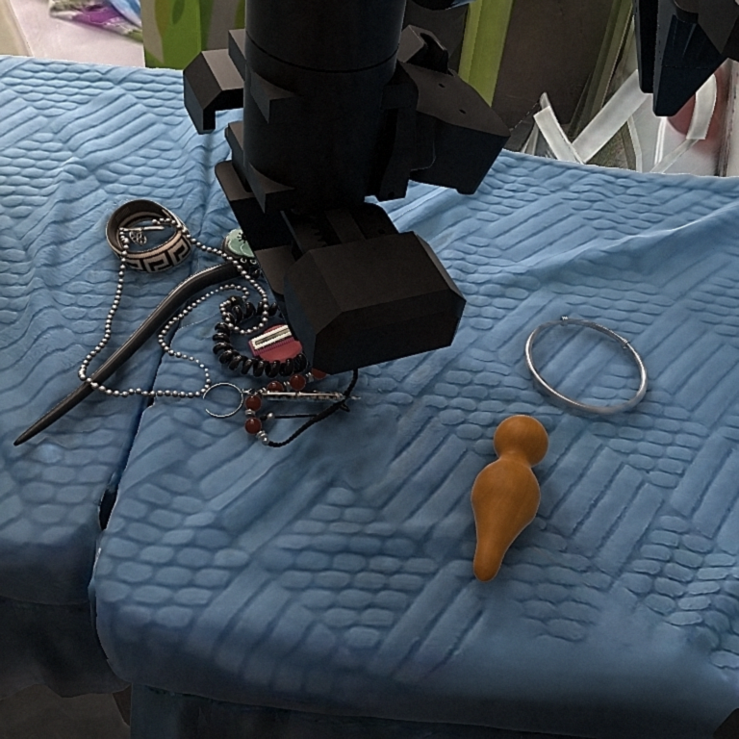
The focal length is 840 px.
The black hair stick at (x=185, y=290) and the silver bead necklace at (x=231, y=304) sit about 1.0in from each other.
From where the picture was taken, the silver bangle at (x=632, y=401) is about 17.3in away.
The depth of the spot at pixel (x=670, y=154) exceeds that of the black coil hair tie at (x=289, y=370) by 11.0in.
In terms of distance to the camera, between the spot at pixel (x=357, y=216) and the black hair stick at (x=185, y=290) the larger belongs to the black hair stick at (x=185, y=290).
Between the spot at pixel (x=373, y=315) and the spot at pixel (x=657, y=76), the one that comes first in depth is the spot at pixel (x=373, y=315).
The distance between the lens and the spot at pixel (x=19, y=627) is 17.7in.
